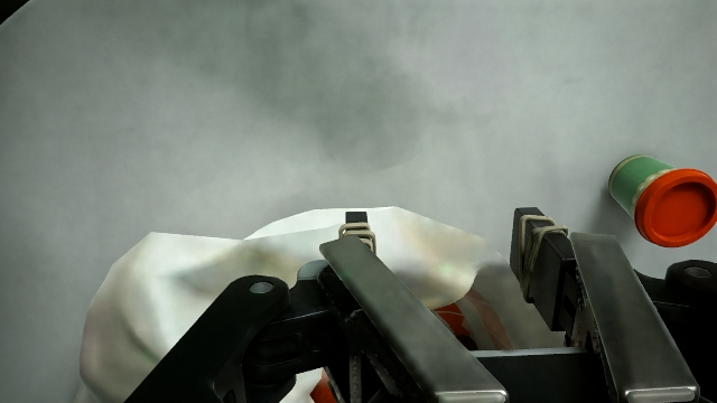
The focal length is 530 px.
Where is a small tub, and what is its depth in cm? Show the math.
Position in the image: (629, 187)
Edges: (616, 201), (655, 159)
Size in pixels = √((655 − 616)² + (201 − 159)²) = 57 px
Actual size ≈ 3.6 cm
Depth = focal length × actual size ÷ size in pixels = 530 × 3.6 ÷ 57 = 33.5 cm
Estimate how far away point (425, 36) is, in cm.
32.3
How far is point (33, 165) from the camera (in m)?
0.341
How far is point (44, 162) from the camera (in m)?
0.341
